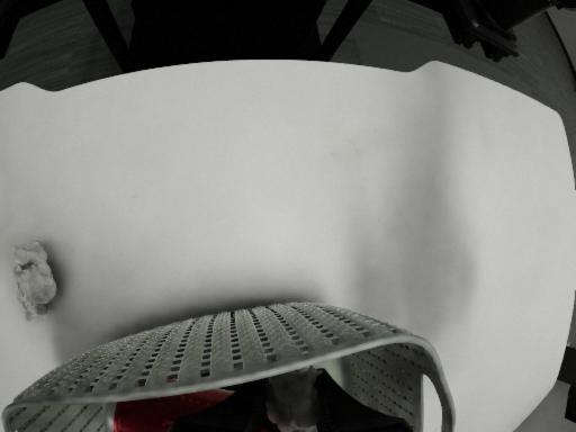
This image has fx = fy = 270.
Looking through the camera, the white waste paper located at 41,285 is about 11.4 cm away.
Along the camera's viewing axis, the point at 285,106 is 17.4 cm out.
The point at 377,21 sits 108.0 cm from the camera.
Along the camera's viewing axis, the point at 437,317 is 19.9 cm out.
Measured from the camera, the point at 386,282 is 18.7 cm away.
The point at 228,387 lies at roughly 15.2 cm from the camera.
The point at 369,285 is at a depth of 18.3 cm.
